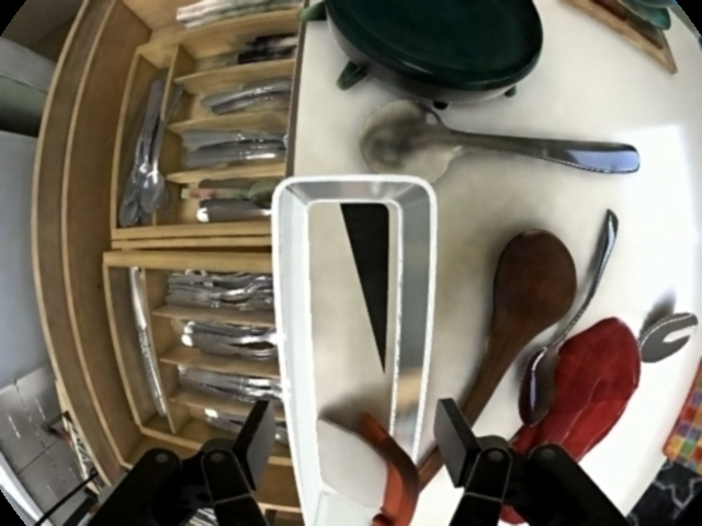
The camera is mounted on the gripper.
How far back from the lens is the long metal spoon at pixel column 425, row 135? Roughly is fine. Reply in plain English.

The camera sees the long metal spoon at pixel column 425, row 135 at a depth of 14 cm.

Please identify which of the scraper at pixel column 336, row 446 and the tray at pixel column 410, row 327 is nearest the camera. Reply in plain English.

Comparing the scraper at pixel column 336, row 446 with the tray at pixel column 410, row 327, the nearer to the camera is the tray.

How far is it from the long metal spoon at pixel column 425, row 135 over to the wooden spoon at pixel column 544, row 263? Roughly is fine. Reply in plain English.

Going straight from the long metal spoon at pixel column 425, row 135 to the wooden spoon at pixel column 544, row 263 covers 10 cm.

The spot at column 136, row 65 vs the wooden spoon at pixel column 544, row 263: is the first one nearer the camera?

No

What's the 3D distance the tray at pixel column 410, row 327 to the spot at column 510, row 45? Roughly is fine. Reply in plain English.

The distance separating the tray at pixel column 410, row 327 and the spot at column 510, row 45 is roughly 16 cm.

Tell me how far it is between the scraper at pixel column 336, row 446 and the spot at column 122, row 450. Roughly is fine. Reply in plain English.

A string stretched from the scraper at pixel column 336, row 446 to the spot at column 122, row 450 would measure 44 cm.

Can you tell how far the spot at column 406, row 2 is from the camera? Roughly is fine. Reply in plain English.

The spot at column 406, row 2 sits 11 cm from the camera.

Let me know the depth of the spot at column 72, row 166. Roughly is fine. Reply in plain English.

Seen from the camera, the spot at column 72, row 166 lies at a depth of 24 cm.

